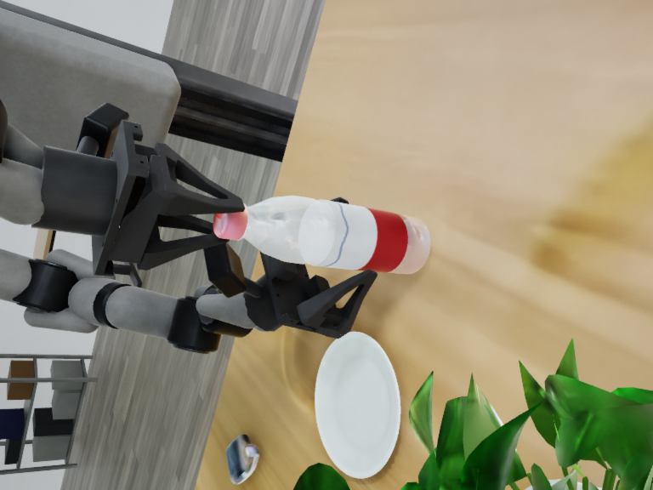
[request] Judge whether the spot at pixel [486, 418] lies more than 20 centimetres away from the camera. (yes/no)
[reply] yes
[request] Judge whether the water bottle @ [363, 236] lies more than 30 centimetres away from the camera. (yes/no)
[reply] yes
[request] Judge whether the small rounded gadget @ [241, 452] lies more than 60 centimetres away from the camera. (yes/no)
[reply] yes
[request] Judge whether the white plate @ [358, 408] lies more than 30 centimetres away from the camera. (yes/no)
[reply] yes
